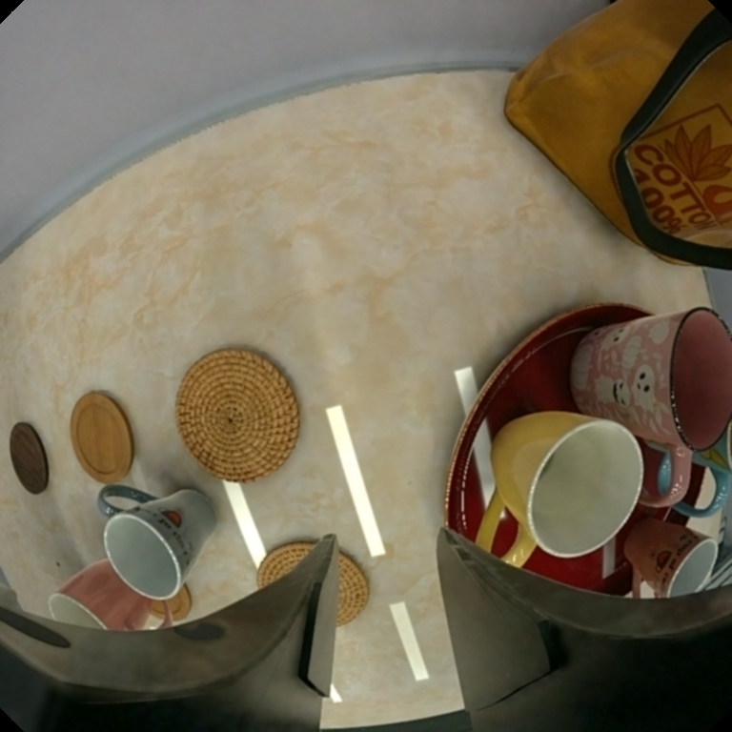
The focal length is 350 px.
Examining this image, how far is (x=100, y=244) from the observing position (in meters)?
0.267

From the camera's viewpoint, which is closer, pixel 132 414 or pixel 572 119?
pixel 572 119

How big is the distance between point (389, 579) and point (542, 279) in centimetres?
28.8

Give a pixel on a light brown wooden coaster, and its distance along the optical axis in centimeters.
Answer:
(92,418), 26.1 centimeters

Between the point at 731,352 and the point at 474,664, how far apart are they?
246 millimetres

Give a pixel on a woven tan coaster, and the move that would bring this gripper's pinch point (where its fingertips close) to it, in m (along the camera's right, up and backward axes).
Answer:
[215,396], offset (-0.127, 0.027, -0.152)

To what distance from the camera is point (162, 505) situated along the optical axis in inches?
8.14

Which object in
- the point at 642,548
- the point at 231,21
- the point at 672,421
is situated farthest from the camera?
the point at 642,548

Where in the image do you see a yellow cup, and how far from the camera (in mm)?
[569,458], 227 mm

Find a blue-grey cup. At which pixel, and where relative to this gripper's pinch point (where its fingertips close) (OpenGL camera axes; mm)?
(166, 535), offset (-137, -58, -74)

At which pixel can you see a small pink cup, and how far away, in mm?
(695,555), 186 mm

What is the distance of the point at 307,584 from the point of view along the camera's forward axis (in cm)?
6.3

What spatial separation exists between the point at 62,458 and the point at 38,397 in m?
0.078

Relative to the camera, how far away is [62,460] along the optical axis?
269 mm

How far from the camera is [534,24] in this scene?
209mm

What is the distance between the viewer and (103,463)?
0.854 feet

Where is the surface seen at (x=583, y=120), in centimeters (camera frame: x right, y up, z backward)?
(18.1, 20.4, -19.5)

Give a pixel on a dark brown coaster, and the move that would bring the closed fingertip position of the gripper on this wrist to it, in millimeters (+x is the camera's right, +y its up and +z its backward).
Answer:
(36,458), offset (-395, -57, -158)

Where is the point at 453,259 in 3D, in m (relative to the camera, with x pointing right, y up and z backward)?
(0.069, 0.084, -0.259)

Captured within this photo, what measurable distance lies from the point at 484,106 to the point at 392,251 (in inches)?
7.52

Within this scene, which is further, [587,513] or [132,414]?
[132,414]

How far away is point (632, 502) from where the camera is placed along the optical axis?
152mm

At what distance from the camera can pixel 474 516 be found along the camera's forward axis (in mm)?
256
